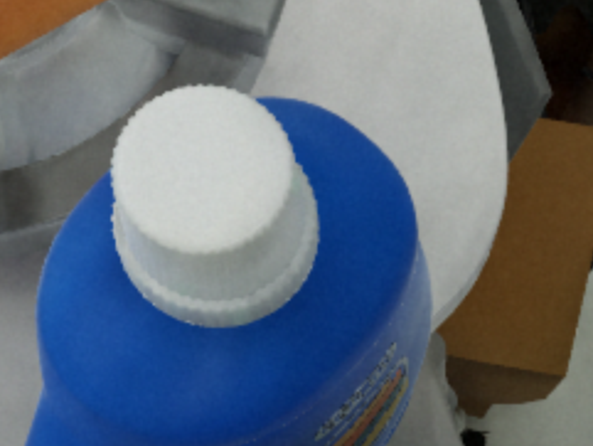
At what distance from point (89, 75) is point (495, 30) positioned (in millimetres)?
165

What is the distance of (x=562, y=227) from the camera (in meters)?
0.816

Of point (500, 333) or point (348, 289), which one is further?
point (500, 333)

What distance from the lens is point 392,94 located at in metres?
0.281

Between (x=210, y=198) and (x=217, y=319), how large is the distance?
0.021 meters

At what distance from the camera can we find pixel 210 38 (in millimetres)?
270

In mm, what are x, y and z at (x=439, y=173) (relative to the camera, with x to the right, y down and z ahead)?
(30, -10, 275)

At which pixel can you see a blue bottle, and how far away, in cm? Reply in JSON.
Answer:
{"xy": [134, 417], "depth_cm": 16.6}

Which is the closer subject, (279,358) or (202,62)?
(279,358)

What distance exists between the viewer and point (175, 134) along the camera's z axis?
0.145 metres

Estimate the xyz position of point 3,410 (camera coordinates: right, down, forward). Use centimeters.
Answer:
(-5.8, 3.7, 26.4)

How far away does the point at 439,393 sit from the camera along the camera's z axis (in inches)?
20.11

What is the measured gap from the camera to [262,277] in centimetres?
15.3

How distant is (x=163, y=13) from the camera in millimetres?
267

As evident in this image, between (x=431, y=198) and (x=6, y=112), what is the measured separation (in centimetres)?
9.1

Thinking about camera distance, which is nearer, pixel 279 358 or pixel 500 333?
pixel 279 358

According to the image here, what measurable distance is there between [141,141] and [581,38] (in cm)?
91.1

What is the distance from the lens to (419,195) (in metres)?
0.274
